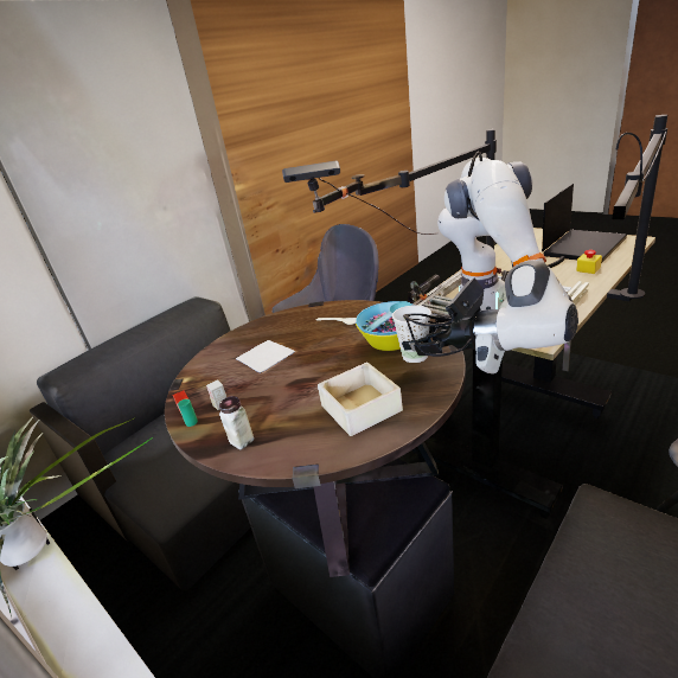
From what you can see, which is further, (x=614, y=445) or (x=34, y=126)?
(x=614, y=445)

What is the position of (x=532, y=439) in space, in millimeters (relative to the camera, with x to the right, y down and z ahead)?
(945, 488, 2295)

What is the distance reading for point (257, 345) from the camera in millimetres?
1345

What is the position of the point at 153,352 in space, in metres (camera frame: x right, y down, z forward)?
(-0.890, 0.064, 2.193)

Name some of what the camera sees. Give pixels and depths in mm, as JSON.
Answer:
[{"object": "wooden box", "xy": [382, 397], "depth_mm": 950}, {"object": "potted green plant", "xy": [12, 539], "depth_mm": 979}, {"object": "laptop", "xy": [560, 248], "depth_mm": 2073}, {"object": "jar", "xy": [236, 437], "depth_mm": 948}, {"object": "white napkin", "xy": [261, 360], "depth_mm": 1257}]

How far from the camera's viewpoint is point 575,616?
1187 millimetres

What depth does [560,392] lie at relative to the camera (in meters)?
2.372

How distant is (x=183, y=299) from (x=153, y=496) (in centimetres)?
114.2

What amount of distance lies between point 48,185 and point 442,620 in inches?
90.76

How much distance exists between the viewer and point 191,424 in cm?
105.7

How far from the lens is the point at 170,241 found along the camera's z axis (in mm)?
2421

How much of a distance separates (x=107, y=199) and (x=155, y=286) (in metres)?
0.488

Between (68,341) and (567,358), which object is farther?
(68,341)

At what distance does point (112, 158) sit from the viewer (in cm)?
210.2

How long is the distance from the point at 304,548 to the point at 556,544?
28.77 inches

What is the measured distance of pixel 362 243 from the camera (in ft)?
9.562

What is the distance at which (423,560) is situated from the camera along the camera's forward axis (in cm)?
133.7
